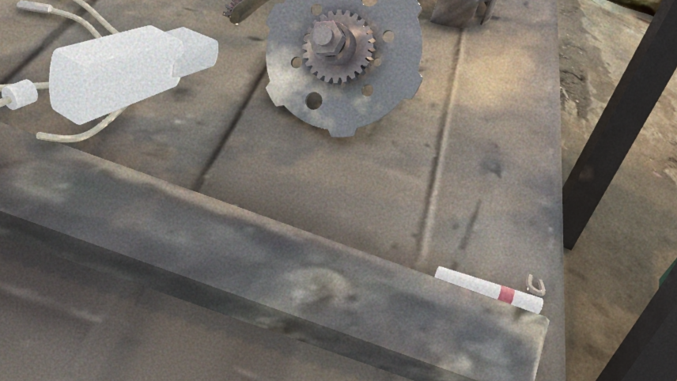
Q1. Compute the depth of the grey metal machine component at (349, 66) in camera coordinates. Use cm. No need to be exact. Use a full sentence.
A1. The camera depth at the grey metal machine component at (349, 66) is 53 centimeters.

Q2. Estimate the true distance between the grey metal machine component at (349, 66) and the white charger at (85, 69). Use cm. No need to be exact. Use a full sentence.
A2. A straight line from the grey metal machine component at (349, 66) to the white charger at (85, 69) would be 17 centimeters long.

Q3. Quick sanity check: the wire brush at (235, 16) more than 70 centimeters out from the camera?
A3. no

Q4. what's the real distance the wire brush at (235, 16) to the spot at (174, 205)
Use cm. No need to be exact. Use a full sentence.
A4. The estimated distance from the spot at (174, 205) to the wire brush at (235, 16) is 17 centimeters.

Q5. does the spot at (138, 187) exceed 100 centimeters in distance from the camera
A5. no

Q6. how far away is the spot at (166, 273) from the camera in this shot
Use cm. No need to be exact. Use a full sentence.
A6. Looking through the camera, the spot at (166, 273) is about 40 centimeters away.

